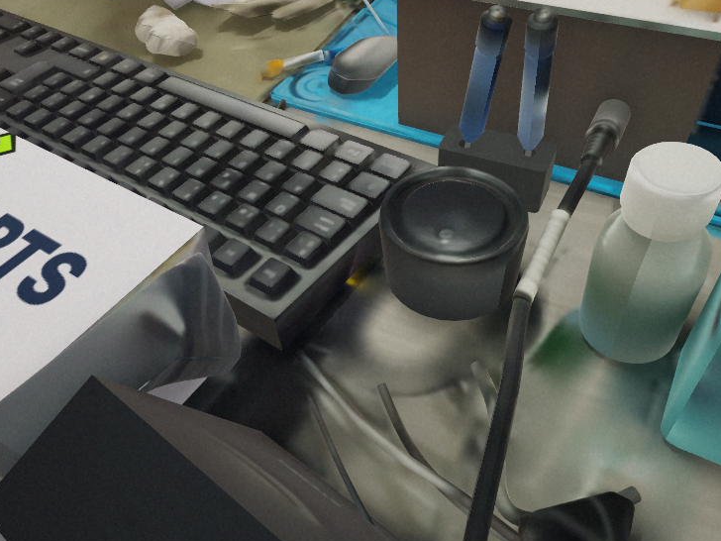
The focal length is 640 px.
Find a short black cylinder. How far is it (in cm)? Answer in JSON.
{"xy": [438, 254], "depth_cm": 27.2}
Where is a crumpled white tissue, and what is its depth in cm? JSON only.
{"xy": [155, 38], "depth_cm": 46.3}
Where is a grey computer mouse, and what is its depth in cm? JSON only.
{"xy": [363, 62], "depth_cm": 41.3}
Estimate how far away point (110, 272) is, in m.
0.225
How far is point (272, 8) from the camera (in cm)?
50.1
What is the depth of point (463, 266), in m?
0.264
